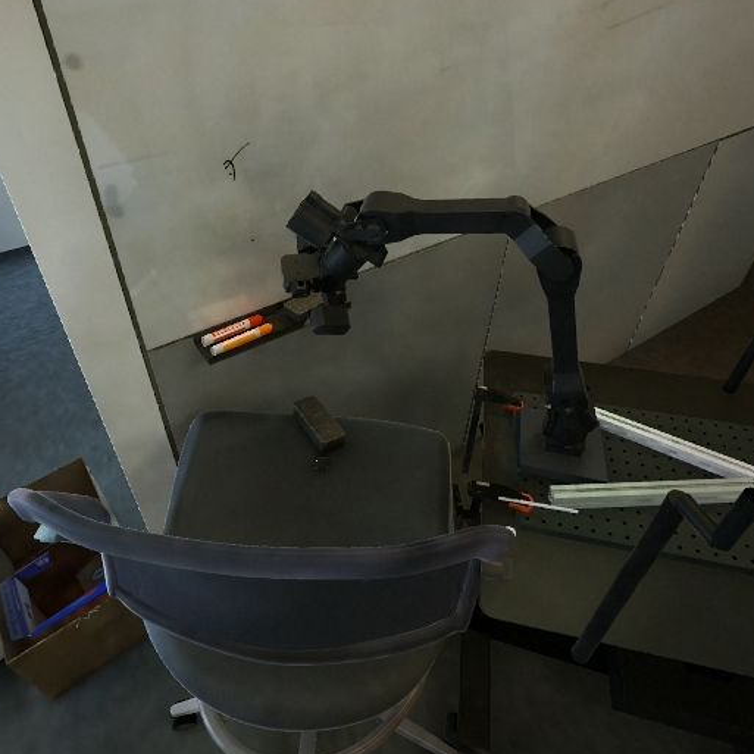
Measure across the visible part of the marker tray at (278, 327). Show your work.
Real span ≈ 18.1 cm
Opposite edges: (199, 351), (285, 316)
Span in pixels = sqrt((285 - 199)^2 + (351 - 316)^2) = 93 px
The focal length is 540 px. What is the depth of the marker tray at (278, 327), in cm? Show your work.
Distance from the camera = focal length * real span / span in pixels = 540 * 18.1 / 93 = 105.1 cm
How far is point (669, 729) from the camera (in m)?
1.285
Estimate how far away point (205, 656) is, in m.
0.752
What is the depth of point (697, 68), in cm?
145.4
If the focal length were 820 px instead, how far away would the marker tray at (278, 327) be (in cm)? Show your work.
Distance from the camera = focal length * real span / span in pixels = 820 * 18.1 / 93 = 159.6 cm
